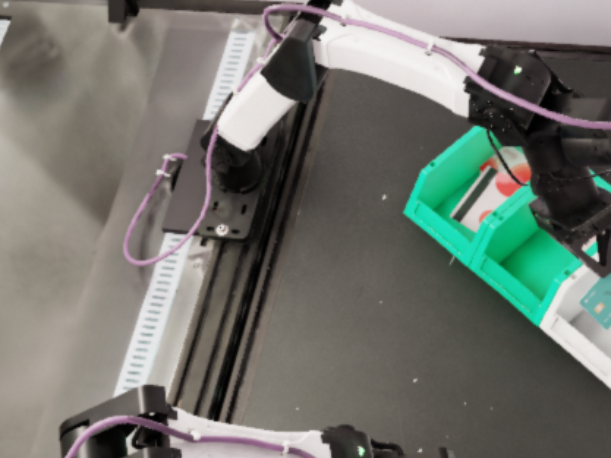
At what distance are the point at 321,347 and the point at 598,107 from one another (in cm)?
52.3

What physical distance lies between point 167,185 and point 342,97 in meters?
0.269

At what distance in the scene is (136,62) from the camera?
7.055ft

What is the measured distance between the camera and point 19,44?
221.2cm

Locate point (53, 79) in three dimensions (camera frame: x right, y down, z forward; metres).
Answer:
(-0.366, -0.217, 2.162)

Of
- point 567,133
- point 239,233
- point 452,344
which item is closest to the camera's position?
point 567,133

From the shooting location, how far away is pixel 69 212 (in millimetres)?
2026

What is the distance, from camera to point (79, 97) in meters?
2.135

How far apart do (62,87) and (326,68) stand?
640mm

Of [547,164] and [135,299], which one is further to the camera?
[135,299]

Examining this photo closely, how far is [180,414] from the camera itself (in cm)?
135.9

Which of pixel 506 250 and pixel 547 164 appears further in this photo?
pixel 506 250

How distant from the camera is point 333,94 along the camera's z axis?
2053mm

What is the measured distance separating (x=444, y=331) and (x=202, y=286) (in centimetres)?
32.5

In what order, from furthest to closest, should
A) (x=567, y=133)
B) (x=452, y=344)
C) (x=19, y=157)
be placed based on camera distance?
1. (x=19, y=157)
2. (x=452, y=344)
3. (x=567, y=133)

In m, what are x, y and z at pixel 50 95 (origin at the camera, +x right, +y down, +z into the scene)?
(-0.367, -0.192, 2.147)

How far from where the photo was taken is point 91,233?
2000 millimetres

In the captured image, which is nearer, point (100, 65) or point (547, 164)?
point (547, 164)

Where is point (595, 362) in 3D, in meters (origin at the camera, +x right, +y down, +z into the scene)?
(0.337, 0.155, 1.718)

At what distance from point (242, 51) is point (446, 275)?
19.08 inches

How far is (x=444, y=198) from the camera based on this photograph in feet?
6.294

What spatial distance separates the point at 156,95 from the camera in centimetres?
210.9

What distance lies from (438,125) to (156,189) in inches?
15.31
